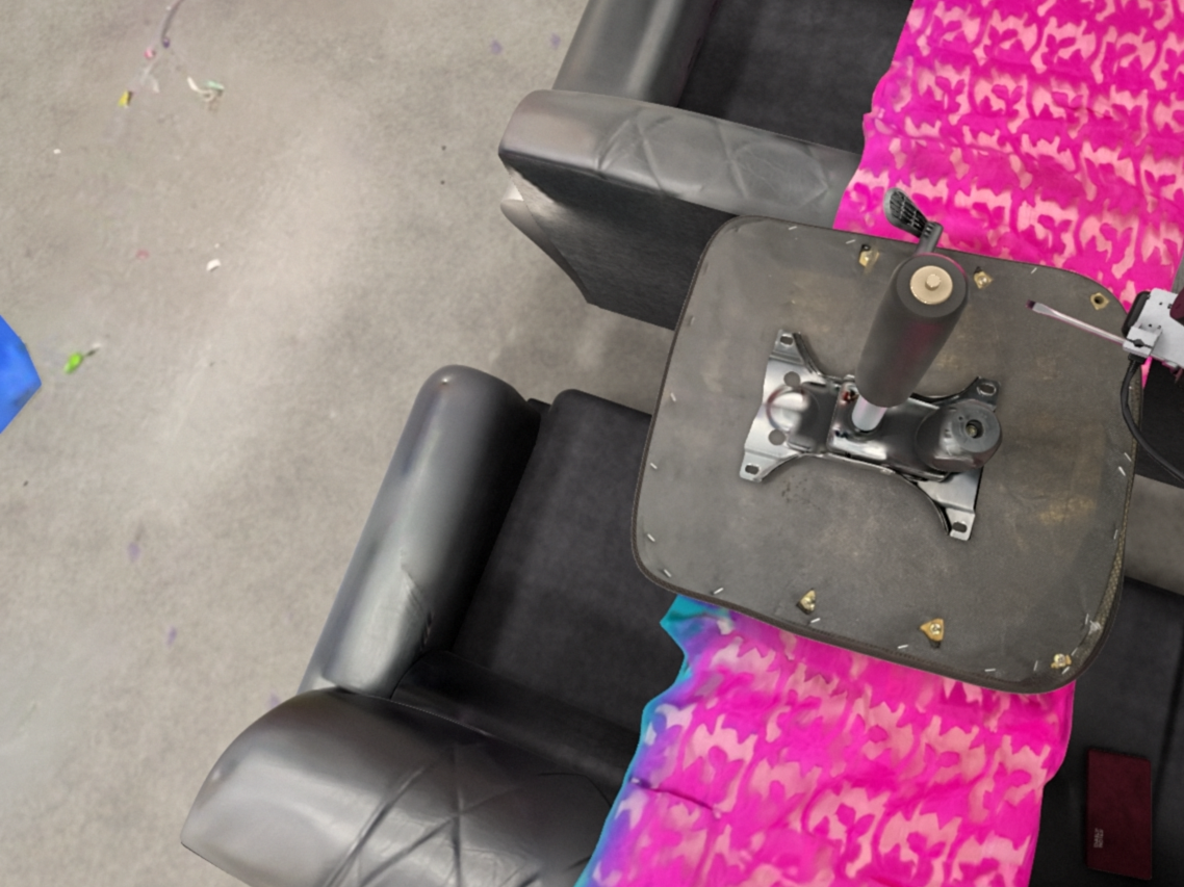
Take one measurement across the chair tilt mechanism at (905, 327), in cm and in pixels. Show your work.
Physical size ≈ 27.1 cm
Edge pixels: (865, 470), (935, 221)
Apparent size = √((935 − 865)² + (470 − 221)²) = 259 px
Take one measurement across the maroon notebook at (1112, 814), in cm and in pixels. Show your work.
Physical size ≈ 8.7 cm
Edge pixels: (1085, 814), (1151, 814)
Apparent size = 1151 − 1085 = 66 px
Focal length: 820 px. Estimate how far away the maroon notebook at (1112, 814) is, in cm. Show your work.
Depth = focal length × physical size / apparent size = 820 × 8.7 / 66 = 108.1 cm
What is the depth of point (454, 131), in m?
1.898
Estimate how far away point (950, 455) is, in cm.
74.2
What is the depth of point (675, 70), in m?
1.421
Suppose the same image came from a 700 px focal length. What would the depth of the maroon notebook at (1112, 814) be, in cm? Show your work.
Depth = focal length × physical size / apparent size = 700 × 8.7 / 66 = 92.3 cm
